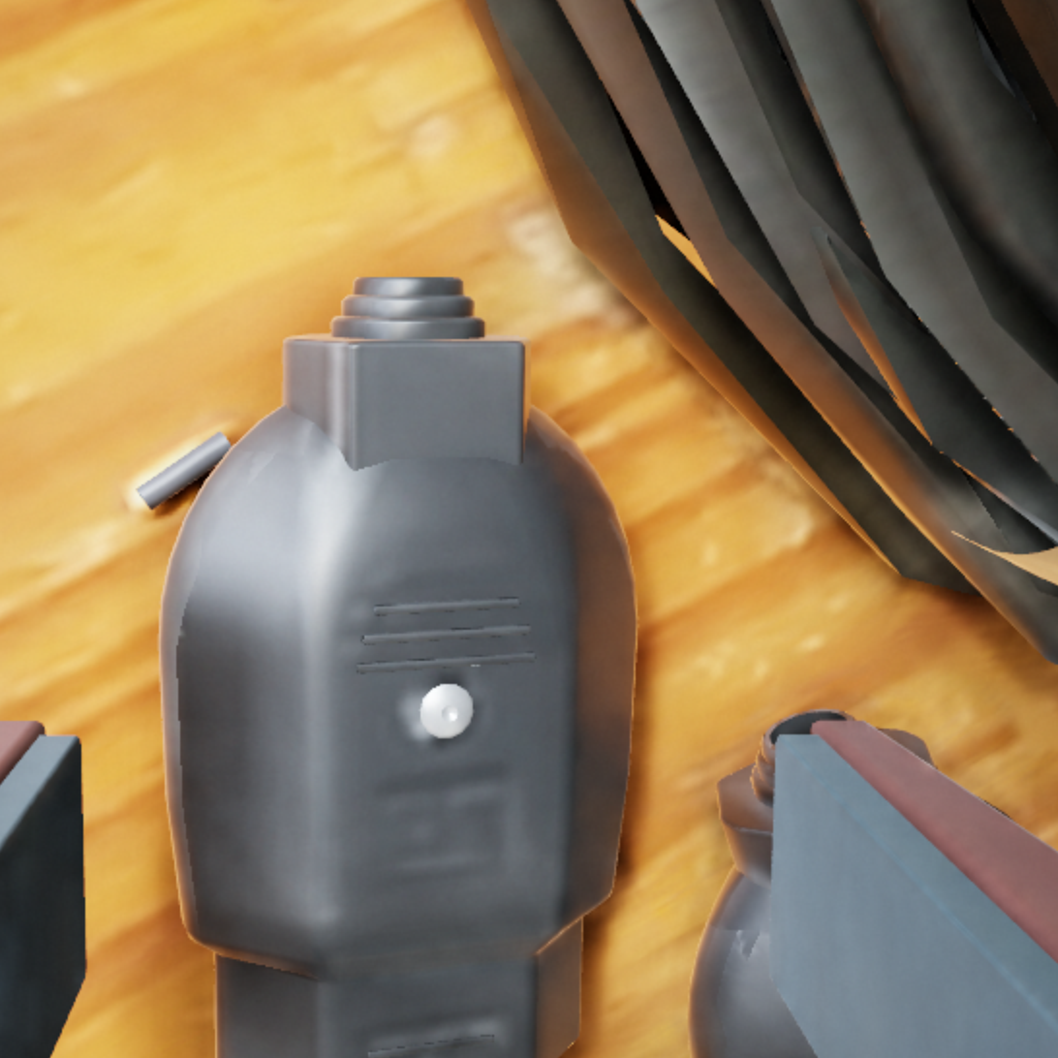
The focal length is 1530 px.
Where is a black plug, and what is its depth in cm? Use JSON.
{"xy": [363, 526], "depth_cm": 12.6}
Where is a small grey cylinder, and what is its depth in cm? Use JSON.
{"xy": [159, 487], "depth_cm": 14.1}
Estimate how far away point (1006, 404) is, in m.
0.121
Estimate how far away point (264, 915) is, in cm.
13.2
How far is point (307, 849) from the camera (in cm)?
12.8
